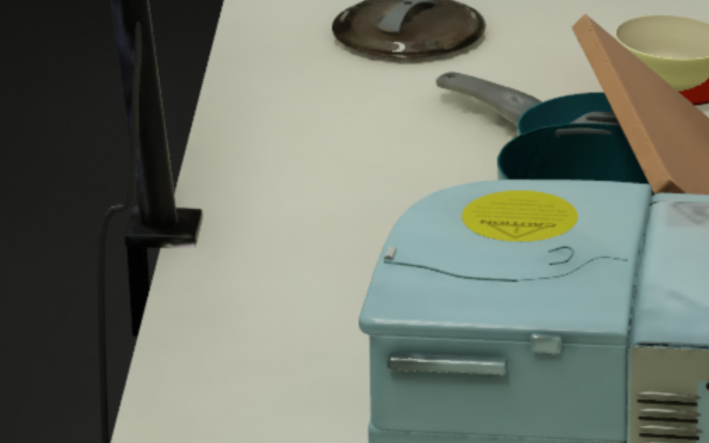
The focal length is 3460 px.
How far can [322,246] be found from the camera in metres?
2.28

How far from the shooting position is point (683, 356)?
1.73 metres

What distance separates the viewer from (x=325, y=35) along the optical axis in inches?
101.77

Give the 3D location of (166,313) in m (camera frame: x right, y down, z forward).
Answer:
(-0.120, 0.058, 2.202)

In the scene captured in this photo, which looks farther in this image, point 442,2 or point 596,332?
point 442,2

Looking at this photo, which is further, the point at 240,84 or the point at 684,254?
the point at 240,84

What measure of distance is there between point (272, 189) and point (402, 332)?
62.0cm

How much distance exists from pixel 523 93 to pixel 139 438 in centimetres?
49.6

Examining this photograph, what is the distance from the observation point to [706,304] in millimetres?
1761

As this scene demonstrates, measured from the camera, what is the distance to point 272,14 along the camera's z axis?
2.62m

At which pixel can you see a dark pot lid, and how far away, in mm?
(391, 37), 2548 mm

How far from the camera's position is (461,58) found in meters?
2.54

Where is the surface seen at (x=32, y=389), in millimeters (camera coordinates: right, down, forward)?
(-341, 178, 3665)

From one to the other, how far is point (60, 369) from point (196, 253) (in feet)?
4.75

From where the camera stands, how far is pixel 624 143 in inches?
88.28

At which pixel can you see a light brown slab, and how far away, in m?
(659, 146), 2.117 m

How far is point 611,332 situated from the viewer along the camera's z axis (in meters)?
1.73

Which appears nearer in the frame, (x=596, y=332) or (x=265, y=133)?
(x=596, y=332)

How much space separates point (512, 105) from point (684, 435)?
696 mm
